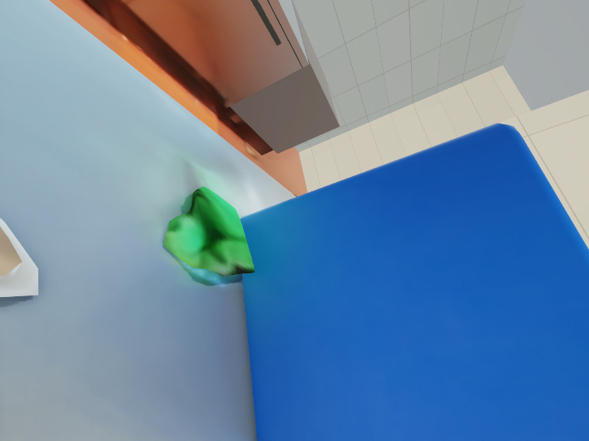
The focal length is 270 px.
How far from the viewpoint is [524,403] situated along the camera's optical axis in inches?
8.99

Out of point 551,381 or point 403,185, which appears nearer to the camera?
point 551,381

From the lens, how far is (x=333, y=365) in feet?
0.976

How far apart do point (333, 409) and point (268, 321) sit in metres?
0.119

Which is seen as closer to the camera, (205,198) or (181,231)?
(181,231)

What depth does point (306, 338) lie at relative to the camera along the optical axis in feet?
1.044

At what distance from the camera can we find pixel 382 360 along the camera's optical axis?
279 millimetres

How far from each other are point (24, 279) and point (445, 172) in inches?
14.45

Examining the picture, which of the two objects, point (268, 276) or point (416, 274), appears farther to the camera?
point (268, 276)

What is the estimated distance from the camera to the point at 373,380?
0.910ft

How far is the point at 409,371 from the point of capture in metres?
0.267

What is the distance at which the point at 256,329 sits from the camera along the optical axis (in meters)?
0.347

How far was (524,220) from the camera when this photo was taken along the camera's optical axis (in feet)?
0.861

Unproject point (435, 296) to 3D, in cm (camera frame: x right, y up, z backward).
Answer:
(14.5, -7.9, -27.6)

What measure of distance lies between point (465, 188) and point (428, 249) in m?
0.078

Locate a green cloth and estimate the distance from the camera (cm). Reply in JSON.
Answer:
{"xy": [212, 235], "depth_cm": 31.6}

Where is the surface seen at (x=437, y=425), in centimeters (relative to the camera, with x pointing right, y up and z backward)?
(13.2, -19.0, -24.7)

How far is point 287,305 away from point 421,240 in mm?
178
